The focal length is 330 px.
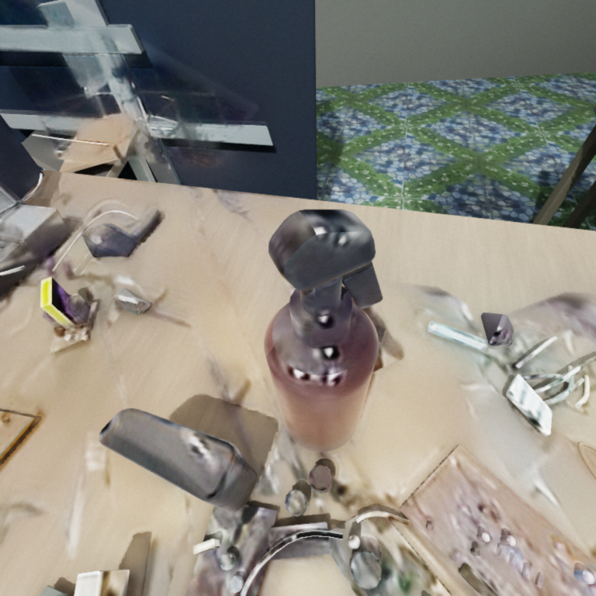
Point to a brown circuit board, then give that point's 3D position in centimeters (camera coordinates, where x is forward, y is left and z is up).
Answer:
(492, 521), at (21.4, -12.7, -14.6)

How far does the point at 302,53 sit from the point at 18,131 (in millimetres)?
888

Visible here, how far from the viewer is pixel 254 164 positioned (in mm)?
1171

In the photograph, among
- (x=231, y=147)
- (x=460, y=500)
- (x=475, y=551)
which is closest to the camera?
(x=475, y=551)

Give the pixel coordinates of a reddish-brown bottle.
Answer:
(338, 386)

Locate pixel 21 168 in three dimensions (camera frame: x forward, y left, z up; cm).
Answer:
(47.9, 40.3, 18.9)

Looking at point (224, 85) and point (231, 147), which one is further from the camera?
point (231, 147)

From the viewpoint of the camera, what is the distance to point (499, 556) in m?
0.201

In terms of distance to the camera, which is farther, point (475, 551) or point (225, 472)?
point (475, 551)

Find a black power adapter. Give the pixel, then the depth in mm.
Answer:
[168, 452], 181 mm

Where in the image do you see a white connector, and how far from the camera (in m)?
(543,415), 0.243 m

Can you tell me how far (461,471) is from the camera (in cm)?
23.3

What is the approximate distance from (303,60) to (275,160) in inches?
12.23

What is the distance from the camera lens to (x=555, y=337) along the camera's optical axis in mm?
290

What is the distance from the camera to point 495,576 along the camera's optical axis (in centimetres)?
19.9

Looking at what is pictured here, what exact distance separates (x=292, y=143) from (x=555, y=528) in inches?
45.34

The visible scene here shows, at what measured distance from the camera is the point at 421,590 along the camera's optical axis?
0.196m

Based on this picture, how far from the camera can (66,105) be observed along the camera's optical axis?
0.964m

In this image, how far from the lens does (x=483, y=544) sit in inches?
8.18

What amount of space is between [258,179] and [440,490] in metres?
1.169

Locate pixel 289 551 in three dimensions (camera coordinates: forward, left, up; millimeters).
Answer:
(204, 6, -157)
